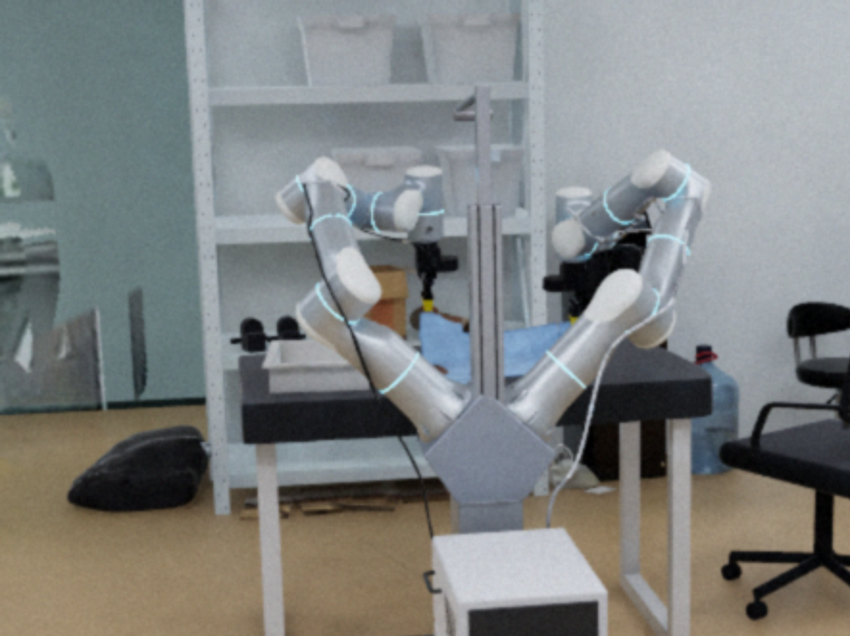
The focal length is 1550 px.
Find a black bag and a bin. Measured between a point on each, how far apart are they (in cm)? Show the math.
Black bag: pixel (114, 489), depth ≈ 559.1 cm
Bin: pixel (477, 39), depth ≈ 543.9 cm
Offset in the image plane ≈ 205.9 cm
Depth offset = 559.1 − 543.9 = 15.2 cm
Distance = √(offset in the image plane² + depth offset²) = √(205.9² + 15.2²) = 206.5 cm
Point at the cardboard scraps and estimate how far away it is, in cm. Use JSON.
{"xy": [377, 496], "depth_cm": 566.8}
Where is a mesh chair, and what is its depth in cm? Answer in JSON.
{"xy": [824, 456], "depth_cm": 432.0}
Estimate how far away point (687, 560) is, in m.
4.102
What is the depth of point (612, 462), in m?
5.845
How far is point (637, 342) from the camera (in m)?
3.603
